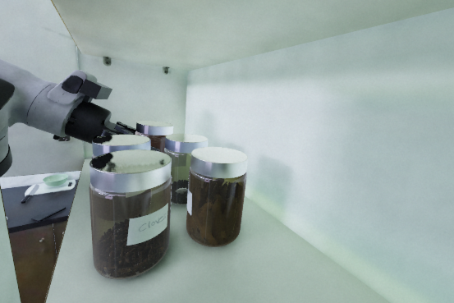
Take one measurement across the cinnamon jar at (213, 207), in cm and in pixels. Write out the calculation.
Real size: about 7.4 cm
Edge pixels: (187, 205), (243, 210)
Size in pixels = sqrt((243 - 187)^2 + (210 - 205)^2) = 56 px
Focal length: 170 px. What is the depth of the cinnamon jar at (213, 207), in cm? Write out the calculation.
Distance = focal length * real size / size in pixels = 170 * 7.4 / 56 = 22.5 cm
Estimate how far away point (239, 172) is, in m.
0.215
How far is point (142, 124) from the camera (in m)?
0.357
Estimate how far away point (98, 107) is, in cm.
34.2
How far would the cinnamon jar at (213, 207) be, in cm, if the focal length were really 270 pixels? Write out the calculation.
Distance = focal length * real size / size in pixels = 270 * 7.4 / 56 = 35.7 cm
